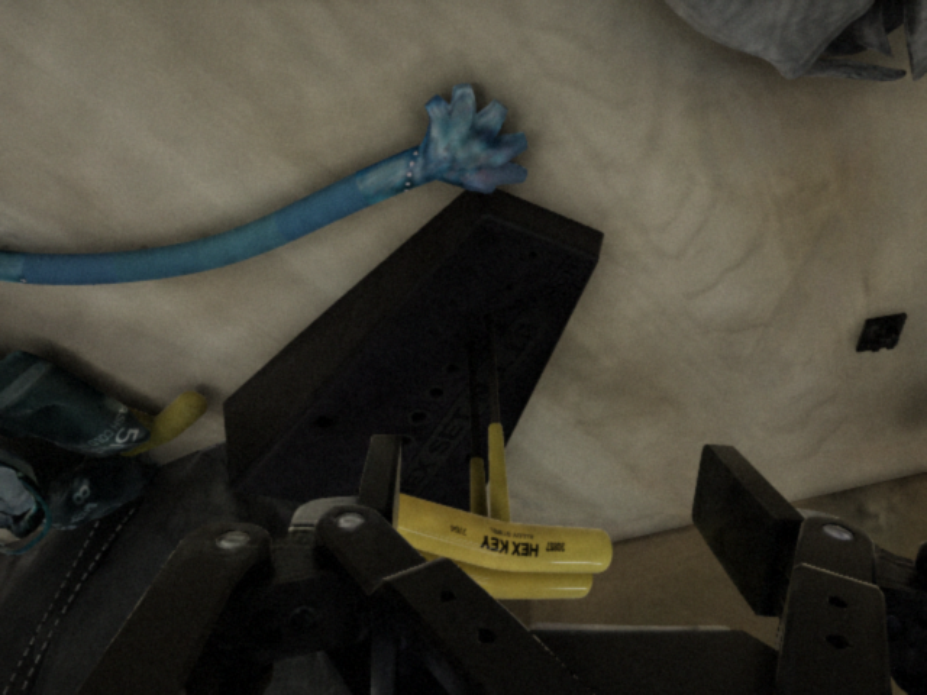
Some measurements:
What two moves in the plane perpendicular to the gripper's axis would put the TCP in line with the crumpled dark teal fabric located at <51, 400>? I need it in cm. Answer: You'd move 20.8cm to the left and 3.7cm down.
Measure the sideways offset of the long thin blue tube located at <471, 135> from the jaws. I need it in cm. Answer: Estimate: 1.6cm to the left.
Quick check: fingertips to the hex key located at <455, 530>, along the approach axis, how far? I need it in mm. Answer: Close to 19mm.
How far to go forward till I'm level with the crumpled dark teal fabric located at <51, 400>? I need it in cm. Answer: Approximately 14.4cm.
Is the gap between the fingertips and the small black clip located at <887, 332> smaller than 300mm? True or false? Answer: True
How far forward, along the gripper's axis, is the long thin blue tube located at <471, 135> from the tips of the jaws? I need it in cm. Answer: 6.2cm in the pointing direction.
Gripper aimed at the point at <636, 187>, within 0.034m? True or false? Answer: False
